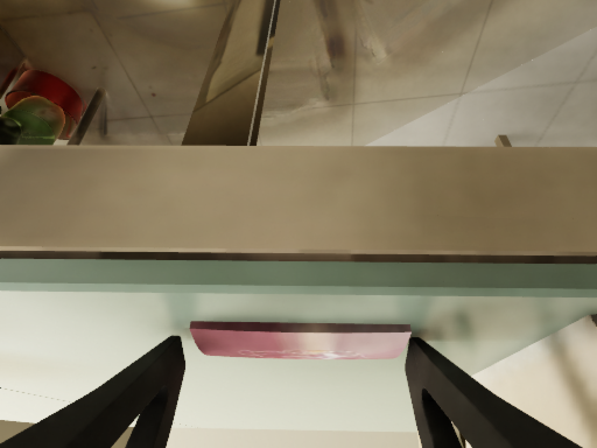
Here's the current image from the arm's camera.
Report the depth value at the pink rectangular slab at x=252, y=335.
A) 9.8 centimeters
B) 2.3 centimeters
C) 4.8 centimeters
A)
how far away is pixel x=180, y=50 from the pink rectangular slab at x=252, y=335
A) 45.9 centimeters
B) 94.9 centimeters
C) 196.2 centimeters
B)
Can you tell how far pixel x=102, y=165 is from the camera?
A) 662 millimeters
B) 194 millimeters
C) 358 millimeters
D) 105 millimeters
D)
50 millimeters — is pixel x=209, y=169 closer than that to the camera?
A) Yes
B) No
B)
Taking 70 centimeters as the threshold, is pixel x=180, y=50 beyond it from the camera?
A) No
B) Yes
B)
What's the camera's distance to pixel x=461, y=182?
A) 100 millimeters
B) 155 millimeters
A)
